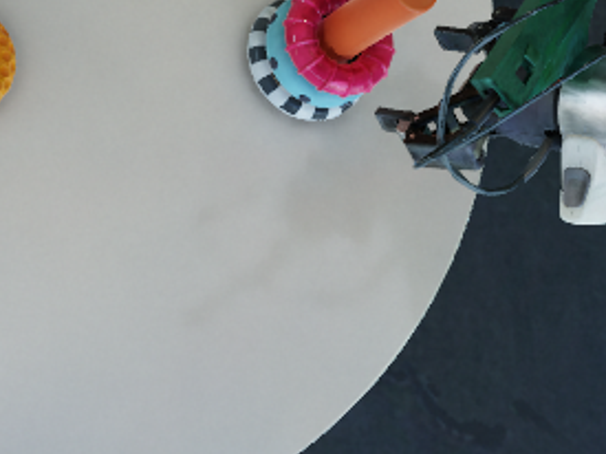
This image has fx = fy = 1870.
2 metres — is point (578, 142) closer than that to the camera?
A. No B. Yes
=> B
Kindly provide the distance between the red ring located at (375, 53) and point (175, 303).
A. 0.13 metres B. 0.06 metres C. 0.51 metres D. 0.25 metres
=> D
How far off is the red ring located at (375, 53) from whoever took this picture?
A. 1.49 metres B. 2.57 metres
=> A
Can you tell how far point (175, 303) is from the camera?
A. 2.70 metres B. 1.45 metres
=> B
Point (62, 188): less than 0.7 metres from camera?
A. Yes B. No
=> B
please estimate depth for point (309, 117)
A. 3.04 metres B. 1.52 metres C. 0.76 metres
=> B
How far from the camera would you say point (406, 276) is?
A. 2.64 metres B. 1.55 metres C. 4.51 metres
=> B
